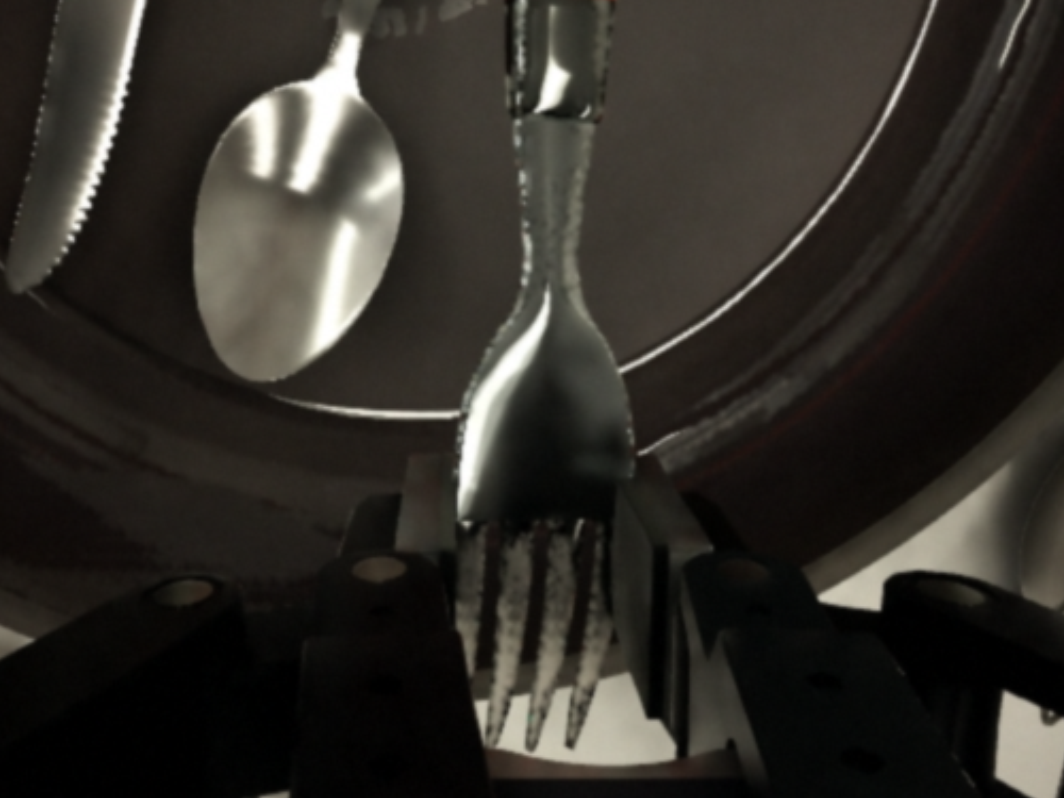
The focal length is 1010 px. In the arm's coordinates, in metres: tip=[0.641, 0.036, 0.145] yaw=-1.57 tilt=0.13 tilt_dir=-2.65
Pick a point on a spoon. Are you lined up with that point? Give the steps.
Spoon: at (258, 230)
Where the gripper would land: (479, 322)
Offset right in the image ≈ -0.048 m
Offset up in the image ≈ 0.024 m
Image right, in the arm's axes = (cos(yaw), sin(yaw)) = (cos(-1.57), sin(-1.57)) = (0.001, -1.000)
Image up, in the arm's axes = (-sin(yaw), cos(yaw)) = (1.000, 0.001)
Move = offset right × image right + offset up × image up = -0.048 × (0.001, -1.000) + 0.024 × (1.000, 0.001) = (0.024, 0.048) m
Target = tip + move = (0.641, 0.036) + (0.024, 0.048) = (0.665, 0.084) m
Distance to move = √(0.024² + 0.048²) = 0.054 m
Lined up (within 0.02 m)? 0.054 ≥ 0.02, so no
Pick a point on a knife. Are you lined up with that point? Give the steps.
Knife: at (92, 73)
Where the gripper would land: (479, 322)
Offset right in the image ≈ -0.080 m
Offset up in the image ≈ 0.056 m
Image right, in the arm's axes = (cos(yaw), sin(yaw)) = (cos(-1.57), sin(-1.57)) = (0.001, -1.000)
Image up, in the arm's axes = (-sin(yaw), cos(yaw)) = (1.000, 0.001)
Move = offset right × image right + offset up × image up = -0.080 × (0.001, -1.000) + 0.056 × (1.000, 0.001) = (0.056, 0.080) m
Target = tip + move = (0.641, 0.036) + (0.056, 0.080) = (0.697, 0.116) m
Distance to move = √(0.056² + 0.080²) = 0.098 m
Lined up (within 0.02 m)? 0.098 ≥ 0.02, so no
